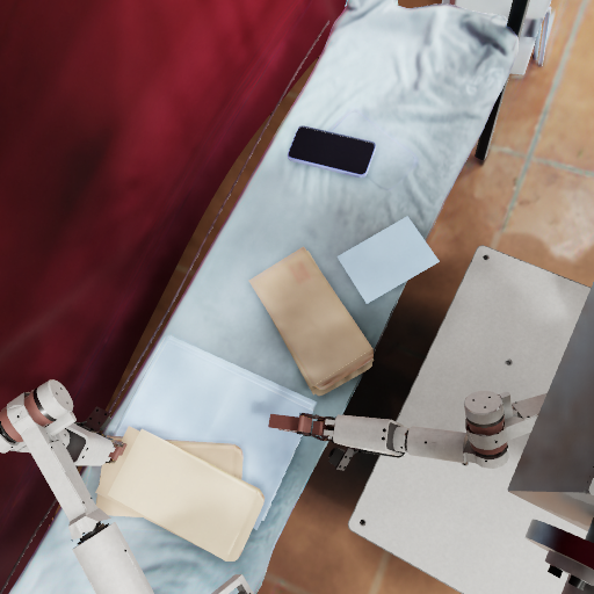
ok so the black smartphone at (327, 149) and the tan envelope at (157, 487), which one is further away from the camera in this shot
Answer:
the black smartphone
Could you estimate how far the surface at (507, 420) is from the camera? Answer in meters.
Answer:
0.74 metres
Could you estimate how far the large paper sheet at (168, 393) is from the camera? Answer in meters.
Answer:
1.05 metres
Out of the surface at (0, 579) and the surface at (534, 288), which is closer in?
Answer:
the surface at (534, 288)
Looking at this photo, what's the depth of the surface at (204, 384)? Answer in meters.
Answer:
1.05 metres
